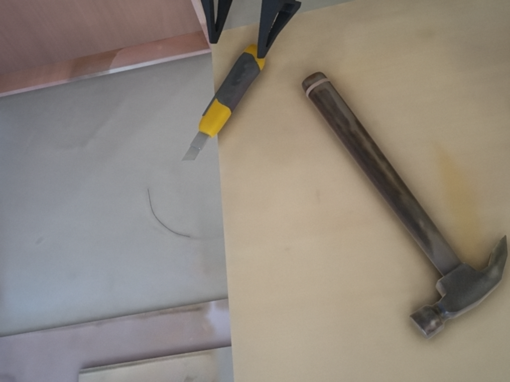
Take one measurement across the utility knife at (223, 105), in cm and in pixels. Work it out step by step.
Real span ≈ 3.0 cm
Edge pixels: (212, 98), (233, 112)
Span in pixels = sqrt((233 - 212)^2 + (112 - 98)^2) = 25 px
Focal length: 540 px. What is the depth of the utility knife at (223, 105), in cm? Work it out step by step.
Distance from the camera = focal length * real span / span in pixels = 540 * 3.0 / 25 = 64.8 cm
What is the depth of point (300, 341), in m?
0.53
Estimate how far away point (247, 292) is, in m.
0.57
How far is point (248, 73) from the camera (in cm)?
65.6
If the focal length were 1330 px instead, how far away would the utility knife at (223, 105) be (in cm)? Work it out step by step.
Distance from the camera = focal length * real span / span in pixels = 1330 * 3.0 / 25 = 159.6 cm
